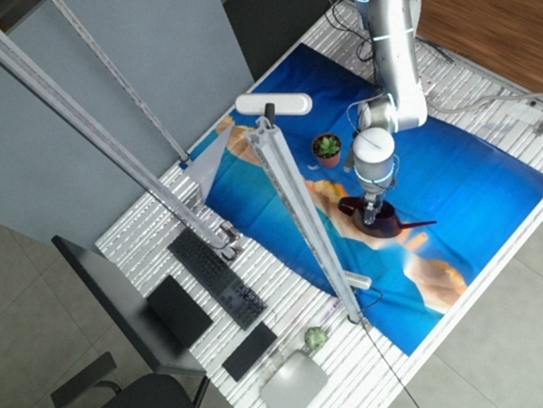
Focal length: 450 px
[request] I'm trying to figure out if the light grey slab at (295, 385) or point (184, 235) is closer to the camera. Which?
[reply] The light grey slab at (295, 385) is closer.
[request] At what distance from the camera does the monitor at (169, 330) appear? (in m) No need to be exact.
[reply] Close to 1.4 m.
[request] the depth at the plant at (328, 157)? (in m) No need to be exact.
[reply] The plant at (328, 157) sits about 1.6 m away.
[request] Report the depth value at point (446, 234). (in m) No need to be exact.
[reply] Estimated at 1.5 m.
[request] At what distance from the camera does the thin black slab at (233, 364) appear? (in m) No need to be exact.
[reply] Approximately 1.5 m.
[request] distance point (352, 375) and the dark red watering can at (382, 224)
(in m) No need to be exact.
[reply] Around 0.5 m, point to point.
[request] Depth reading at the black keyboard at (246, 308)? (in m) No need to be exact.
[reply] About 1.6 m from the camera.
